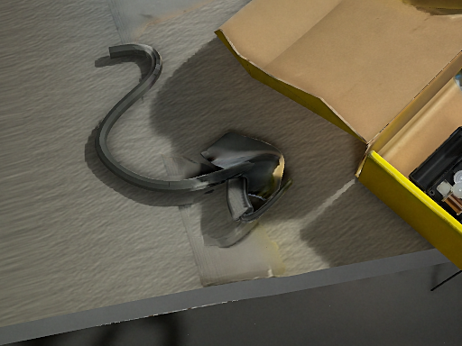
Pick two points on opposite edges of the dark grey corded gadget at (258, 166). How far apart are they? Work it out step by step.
Real size ≈ 5.1 cm
Edge pixels: (226, 183), (282, 155)
Size in the image = √((282 − 226)² + (183 − 155)²) = 63 px
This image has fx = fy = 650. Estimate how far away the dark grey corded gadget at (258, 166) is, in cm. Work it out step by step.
Depth = focal length × real size / size in the image = 650 × 5.1 / 63 = 52.6 cm
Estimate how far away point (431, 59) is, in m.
0.510
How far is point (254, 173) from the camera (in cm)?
50.7
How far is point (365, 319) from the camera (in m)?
1.025
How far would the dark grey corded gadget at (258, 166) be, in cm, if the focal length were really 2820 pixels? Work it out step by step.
Depth = focal length × real size / size in the image = 2820 × 5.1 / 63 = 228.3 cm
